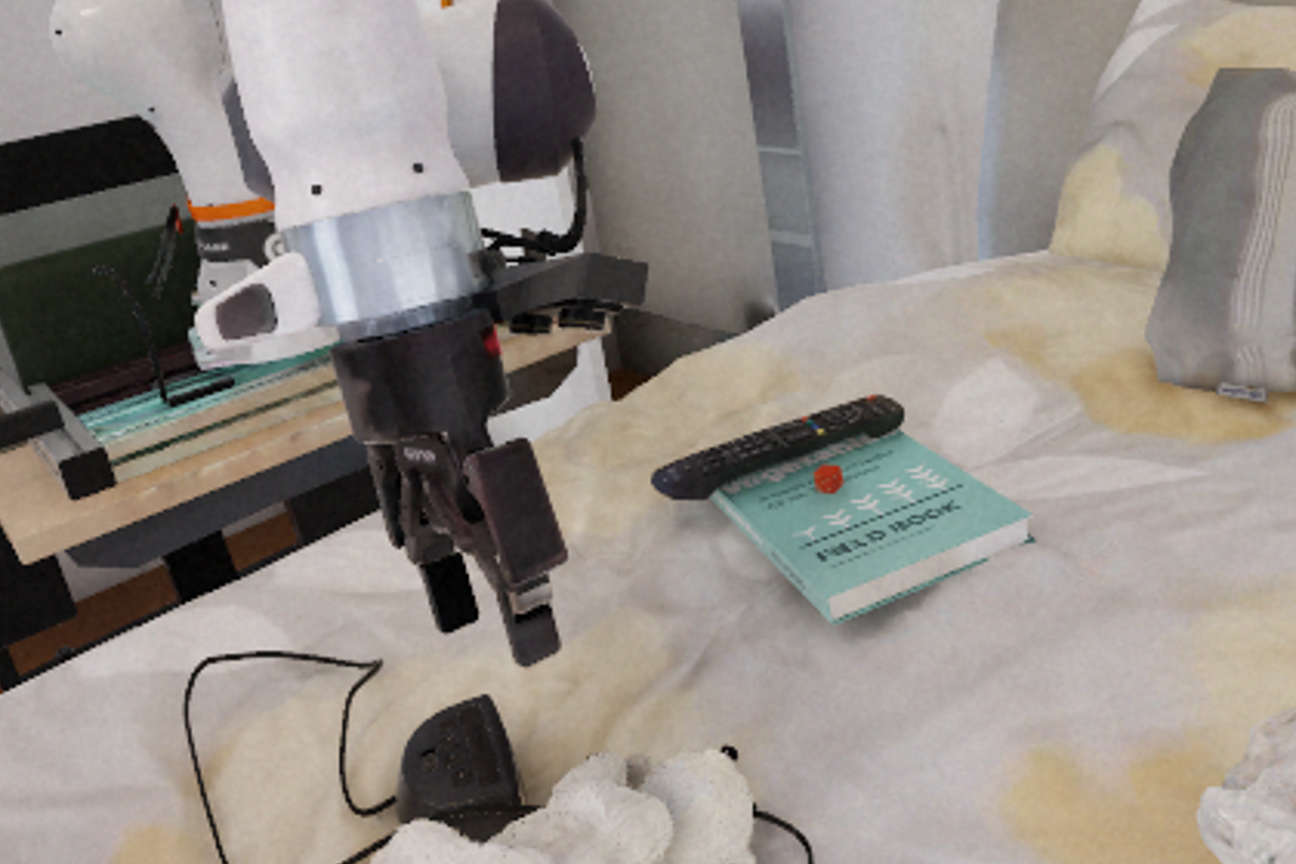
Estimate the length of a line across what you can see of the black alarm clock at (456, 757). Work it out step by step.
Real size ≈ 6.6 cm
Opposite edges: (398, 768), (512, 748)
Size in pixels = √((512 − 398)² + (768 − 748)²) = 116 px
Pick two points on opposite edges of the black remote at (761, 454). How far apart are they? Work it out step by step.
Real size ≈ 21.2 cm
Opposite edges: (657, 491), (900, 406)
Size in pixels = √((900 − 657)² + (491 − 406)²) = 257 px
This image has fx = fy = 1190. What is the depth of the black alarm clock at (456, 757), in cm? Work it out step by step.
Depth = focal length × real size / size in pixels = 1190 × 6.6 / 116 = 67.7 cm
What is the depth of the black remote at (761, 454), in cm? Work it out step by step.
Depth = focal length × real size / size in pixels = 1190 × 21.2 / 257 = 98.2 cm
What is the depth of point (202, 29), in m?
1.11
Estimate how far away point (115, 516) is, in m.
1.07
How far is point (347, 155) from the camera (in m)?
0.51
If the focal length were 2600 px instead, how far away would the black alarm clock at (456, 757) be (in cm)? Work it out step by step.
Depth = focal length × real size / size in pixels = 2600 × 6.6 / 116 = 147.9 cm
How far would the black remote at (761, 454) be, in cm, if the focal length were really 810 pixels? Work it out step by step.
Depth = focal length × real size / size in pixels = 810 × 21.2 / 257 = 66.8 cm
